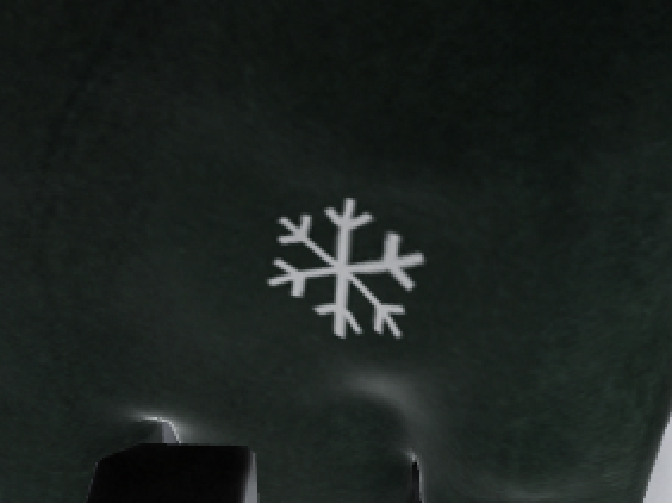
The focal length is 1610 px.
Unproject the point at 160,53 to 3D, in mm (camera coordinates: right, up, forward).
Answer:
(-12, 13, 110)

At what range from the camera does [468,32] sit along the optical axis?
10.2 centimetres

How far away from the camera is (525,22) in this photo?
3.97 inches

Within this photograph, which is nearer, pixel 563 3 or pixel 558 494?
pixel 563 3

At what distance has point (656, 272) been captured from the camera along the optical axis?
4.59 inches

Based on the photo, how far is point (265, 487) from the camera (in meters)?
0.149

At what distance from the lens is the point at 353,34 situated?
103 millimetres

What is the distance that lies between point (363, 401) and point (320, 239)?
0.022 metres

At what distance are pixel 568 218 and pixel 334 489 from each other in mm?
46

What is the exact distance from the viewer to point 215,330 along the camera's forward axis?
0.132m

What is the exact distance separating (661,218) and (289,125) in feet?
0.088

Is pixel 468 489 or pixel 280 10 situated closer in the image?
pixel 280 10

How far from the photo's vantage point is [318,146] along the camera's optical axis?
11.3cm

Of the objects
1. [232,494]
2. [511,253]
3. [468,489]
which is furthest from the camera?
[468,489]

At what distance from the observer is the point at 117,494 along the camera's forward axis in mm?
84

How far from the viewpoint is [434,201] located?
11.4 cm

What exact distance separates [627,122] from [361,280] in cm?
2.7

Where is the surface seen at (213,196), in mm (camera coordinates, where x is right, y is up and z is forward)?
(-9, 4, 121)

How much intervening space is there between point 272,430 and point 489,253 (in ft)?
0.113

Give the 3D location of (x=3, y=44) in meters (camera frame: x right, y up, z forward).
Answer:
(-0.023, 0.014, 0.113)

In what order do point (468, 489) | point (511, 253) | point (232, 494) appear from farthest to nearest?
1. point (468, 489)
2. point (511, 253)
3. point (232, 494)

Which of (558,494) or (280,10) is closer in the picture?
(280,10)
